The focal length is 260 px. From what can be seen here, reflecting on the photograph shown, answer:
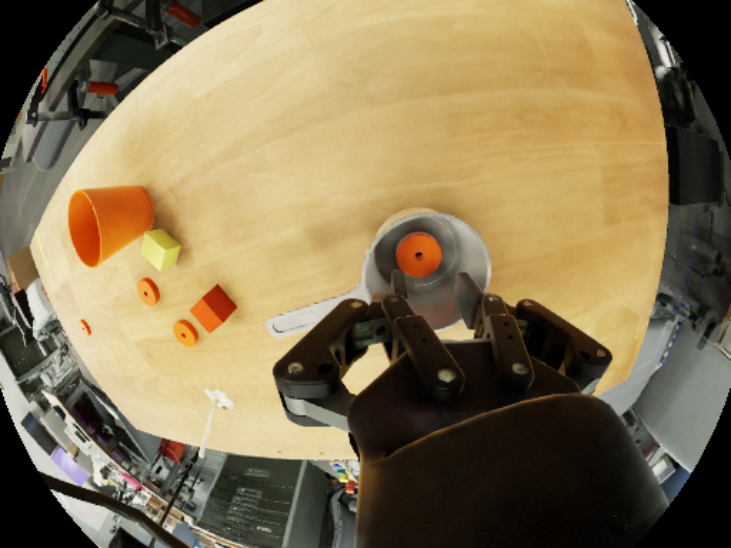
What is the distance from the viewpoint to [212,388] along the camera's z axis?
12.53 inches

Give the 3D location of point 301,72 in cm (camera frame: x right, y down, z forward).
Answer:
(-5.1, -16.3, 16.5)

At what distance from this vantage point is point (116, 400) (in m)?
0.417

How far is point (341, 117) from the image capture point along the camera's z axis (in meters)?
0.180

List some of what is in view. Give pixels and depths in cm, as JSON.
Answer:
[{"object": "thin rod", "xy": [219, 400], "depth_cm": 31.9}, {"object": "orange disk", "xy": [183, 331], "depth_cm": 26.5}, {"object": "red block", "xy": [209, 304], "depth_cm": 22.0}, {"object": "orange cup", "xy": [96, 239], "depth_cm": 17.4}, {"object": "yellow block", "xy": [160, 246], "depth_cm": 20.2}]

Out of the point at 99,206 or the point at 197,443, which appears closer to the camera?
the point at 99,206

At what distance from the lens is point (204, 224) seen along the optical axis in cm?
22.1

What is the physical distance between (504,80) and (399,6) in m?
0.108

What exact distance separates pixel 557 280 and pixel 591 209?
8.3 cm

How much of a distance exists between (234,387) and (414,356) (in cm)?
32.6

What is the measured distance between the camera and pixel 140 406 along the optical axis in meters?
0.394

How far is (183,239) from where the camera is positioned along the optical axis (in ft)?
0.747

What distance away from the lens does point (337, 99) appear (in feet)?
0.572

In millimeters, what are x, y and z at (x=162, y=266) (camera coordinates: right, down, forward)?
(-205, -8, 211)

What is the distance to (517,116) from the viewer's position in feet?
0.548

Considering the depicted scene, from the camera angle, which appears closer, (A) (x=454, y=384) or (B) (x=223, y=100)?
(A) (x=454, y=384)

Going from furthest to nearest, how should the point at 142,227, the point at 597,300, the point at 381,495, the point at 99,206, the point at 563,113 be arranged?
the point at 597,300, the point at 142,227, the point at 563,113, the point at 99,206, the point at 381,495

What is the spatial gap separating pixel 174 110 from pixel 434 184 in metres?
0.259
